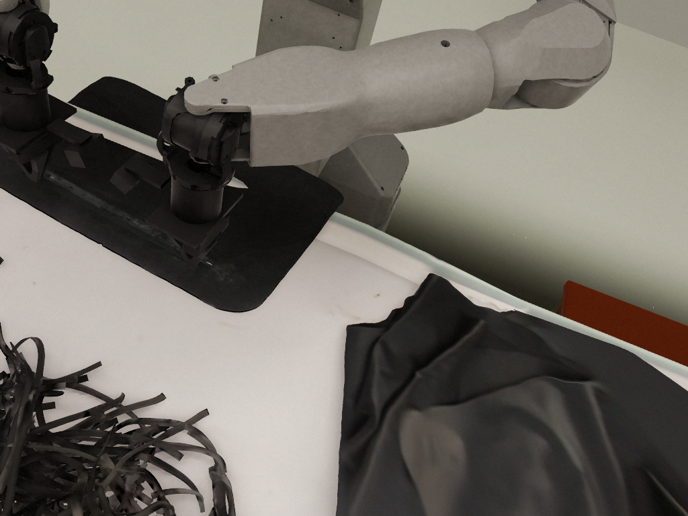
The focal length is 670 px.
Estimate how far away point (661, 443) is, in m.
0.791
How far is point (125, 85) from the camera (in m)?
1.070
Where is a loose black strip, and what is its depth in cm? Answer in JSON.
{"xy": [115, 413], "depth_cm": 70.6}
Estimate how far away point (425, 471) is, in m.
0.712
